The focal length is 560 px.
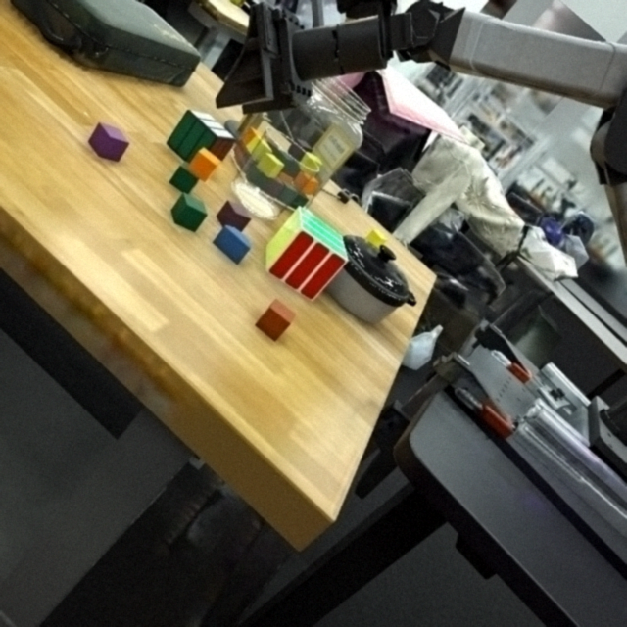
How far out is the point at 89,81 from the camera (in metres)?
0.725

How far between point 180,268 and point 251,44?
298 mm

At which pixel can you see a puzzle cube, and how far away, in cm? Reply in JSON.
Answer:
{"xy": [301, 237], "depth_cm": 62.9}

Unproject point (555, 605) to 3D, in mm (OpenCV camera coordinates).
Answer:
(192, 232, 447)

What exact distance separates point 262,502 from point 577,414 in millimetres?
507

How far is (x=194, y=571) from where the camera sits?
115.3 cm

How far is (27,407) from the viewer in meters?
0.976

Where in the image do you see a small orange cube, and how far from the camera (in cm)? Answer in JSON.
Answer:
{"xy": [203, 162], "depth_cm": 64.4}

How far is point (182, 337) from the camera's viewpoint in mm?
449

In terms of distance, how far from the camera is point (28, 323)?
1352 millimetres

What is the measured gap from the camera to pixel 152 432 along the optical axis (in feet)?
1.905

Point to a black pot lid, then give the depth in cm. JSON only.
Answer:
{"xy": [373, 266], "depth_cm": 70.5}

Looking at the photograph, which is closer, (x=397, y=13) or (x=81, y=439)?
(x=397, y=13)

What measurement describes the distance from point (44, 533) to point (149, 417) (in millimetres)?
232

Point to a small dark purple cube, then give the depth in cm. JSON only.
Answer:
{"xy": [237, 213], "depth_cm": 65.3}

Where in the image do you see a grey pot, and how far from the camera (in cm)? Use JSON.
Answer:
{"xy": [351, 291], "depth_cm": 70.9}

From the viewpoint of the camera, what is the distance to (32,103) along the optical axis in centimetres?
57.6

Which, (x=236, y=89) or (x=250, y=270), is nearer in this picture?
(x=250, y=270)

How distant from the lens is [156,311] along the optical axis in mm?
452

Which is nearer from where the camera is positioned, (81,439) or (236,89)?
(236,89)

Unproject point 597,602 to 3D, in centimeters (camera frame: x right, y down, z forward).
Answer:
(24.9, 25.3, 49.4)

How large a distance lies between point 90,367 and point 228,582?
60.0 cm
